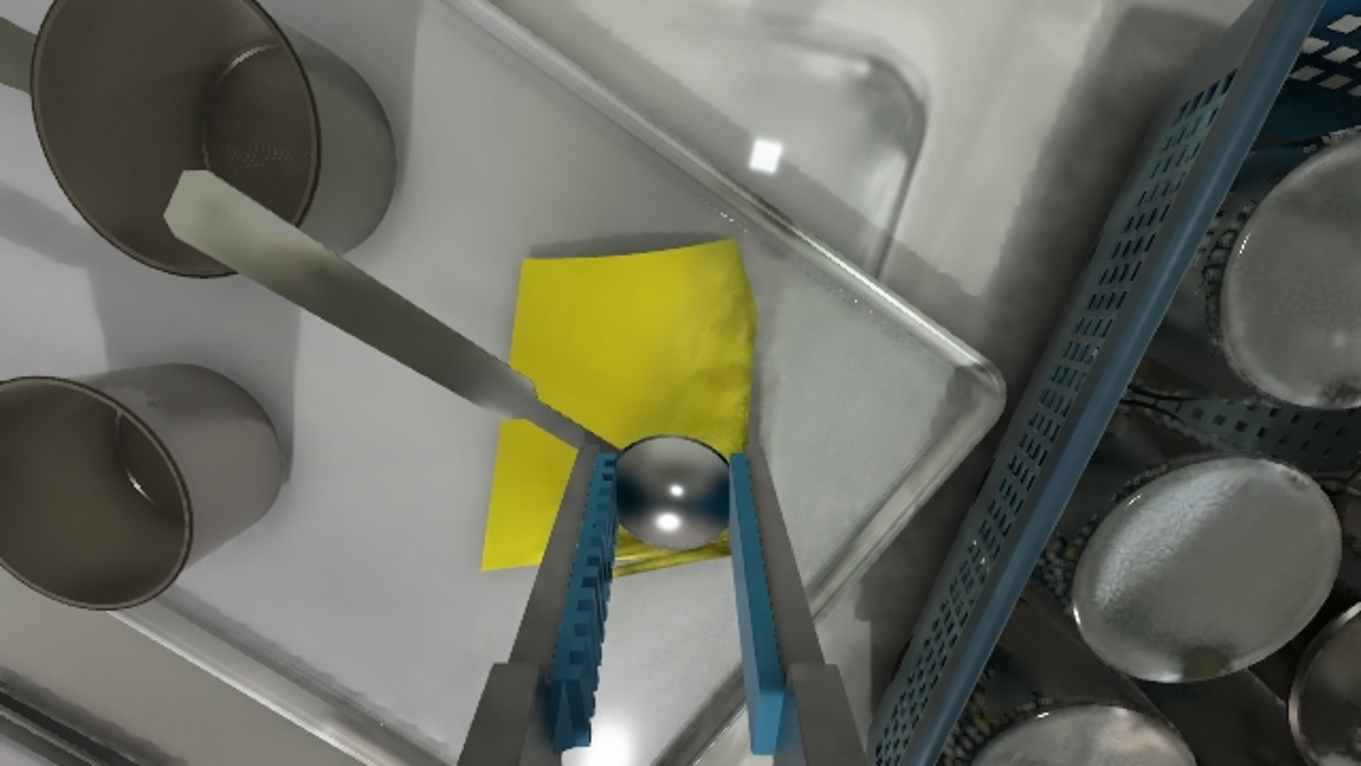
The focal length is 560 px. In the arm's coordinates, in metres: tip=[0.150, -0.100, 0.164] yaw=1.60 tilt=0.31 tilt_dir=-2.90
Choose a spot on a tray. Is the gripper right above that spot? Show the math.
Tray: at (22, 707)
Going straight down, the gripper lands at: (694, 373)
Gap right in the picture ≈ -0.342 m
Gap up in the picture ≈ -0.180 m
Picture right, in the arm's axes = (cos(yaw), sin(yaw)) = (cos(1.60), sin(1.60)) = (-0.029, 1.000)
Picture up, in the arm's axes = (-sin(yaw), cos(yaw)) = (-1.000, -0.029)
Move = gap right * picture right + gap up * picture up = -0.342 * (-0.029, 1.000) + (-0.180) * (-1.000, -0.029) = (0.190, -0.337) m
New position = tip + move = (0.150, -0.100) + (0.190, -0.337) = (0.340, -0.437) m
Distance to move = sqrt(0.190^2 + (-0.337)^2) = 0.387 m
Lined up (within 0.02 m)? 0.387 >= 0.02, so no
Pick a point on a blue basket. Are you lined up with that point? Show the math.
Blue basket: at (1257, 84)
Going straight down, the gripper lands at: (694, 373)
Gap right in the picture ≈ 0.128 m
Gap up in the picture ≈ 0.083 m
Picture right, in the arm's axes = (cos(yaw), sin(yaw)) = (cos(1.60), sin(1.60)) = (-0.029, 1.000)
Picture up, in the arm's axes = (-sin(yaw), cos(yaw)) = (-1.000, -0.029)
Move = gap right * picture right + gap up * picture up = 0.128 * (-0.029, 1.000) + 0.083 * (-1.000, -0.029) = (-0.087, 0.126) m
New position = tip + move = (0.150, -0.100) + (-0.087, 0.126) = (0.063, 0.026) m
Distance to move = sqrt((-0.087)^2 + 0.126^2) = 0.153 m
Lined up (within 0.02 m)? 0.153 >= 0.02, so no
